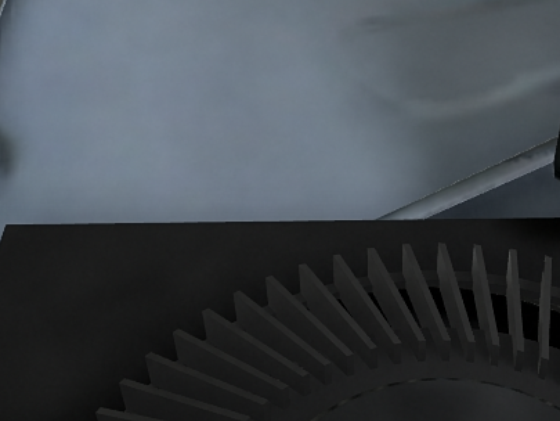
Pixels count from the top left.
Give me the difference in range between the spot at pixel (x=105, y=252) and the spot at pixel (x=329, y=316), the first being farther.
3.2 centimetres
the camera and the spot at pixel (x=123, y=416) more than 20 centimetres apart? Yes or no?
No
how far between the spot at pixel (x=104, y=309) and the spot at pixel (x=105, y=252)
0.8 centimetres
